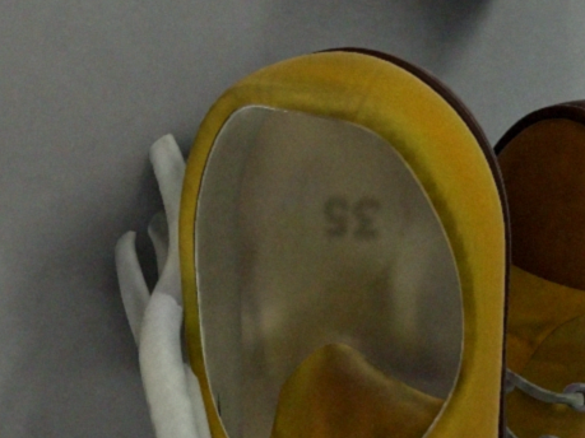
Input: The point at (63, 382) is it farther from camera than the point at (0, 31)? Answer yes or no.
Output: yes
Input: How far into the scene is the point at (427, 130), counting from the camera, in m?
Output: 0.087
Input: Depth to the point at (390, 304), please. Measure in m.
Output: 0.137
